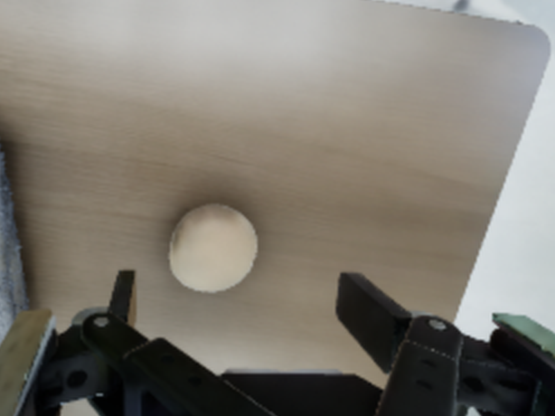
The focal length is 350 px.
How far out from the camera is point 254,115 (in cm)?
21.5

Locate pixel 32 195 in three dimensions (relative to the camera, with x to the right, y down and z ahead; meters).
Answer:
(-0.151, -0.008, 0.180)

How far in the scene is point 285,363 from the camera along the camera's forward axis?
0.868ft

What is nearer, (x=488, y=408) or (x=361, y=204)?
(x=488, y=408)

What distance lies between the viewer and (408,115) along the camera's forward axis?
0.805 feet

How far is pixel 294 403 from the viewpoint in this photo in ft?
0.283

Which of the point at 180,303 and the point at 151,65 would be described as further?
the point at 180,303

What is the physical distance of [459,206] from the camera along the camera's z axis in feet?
0.892

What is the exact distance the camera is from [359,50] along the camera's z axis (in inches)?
8.88

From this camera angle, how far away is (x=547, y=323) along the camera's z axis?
133.2cm

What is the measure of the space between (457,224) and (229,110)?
0.162 meters

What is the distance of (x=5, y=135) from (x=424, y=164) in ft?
0.833

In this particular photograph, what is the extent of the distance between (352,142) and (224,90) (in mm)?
83

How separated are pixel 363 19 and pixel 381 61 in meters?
0.026

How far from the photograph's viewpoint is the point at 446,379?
97 mm

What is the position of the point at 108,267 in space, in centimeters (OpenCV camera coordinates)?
(-11.1, 3.8, 20.7)
